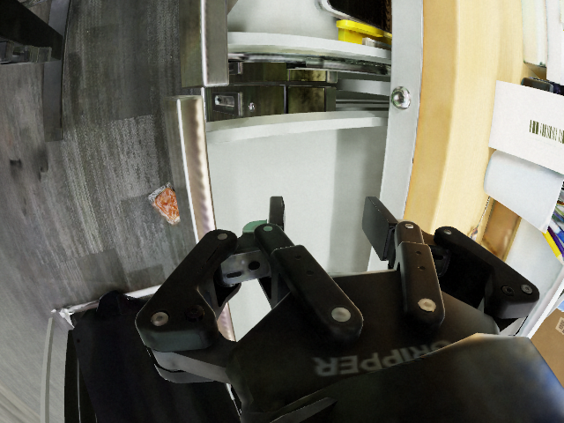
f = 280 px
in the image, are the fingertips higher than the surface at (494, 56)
No
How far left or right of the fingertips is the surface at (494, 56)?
Right: 19.1 centimetres
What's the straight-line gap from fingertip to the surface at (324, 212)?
~20.9 centimetres
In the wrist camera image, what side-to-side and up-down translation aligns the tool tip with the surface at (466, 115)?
Right: 13.6 centimetres, up: 6.0 centimetres
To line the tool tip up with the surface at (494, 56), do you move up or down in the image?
Up
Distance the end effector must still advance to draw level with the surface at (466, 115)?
~5.7 centimetres
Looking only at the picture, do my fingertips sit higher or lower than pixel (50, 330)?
Higher
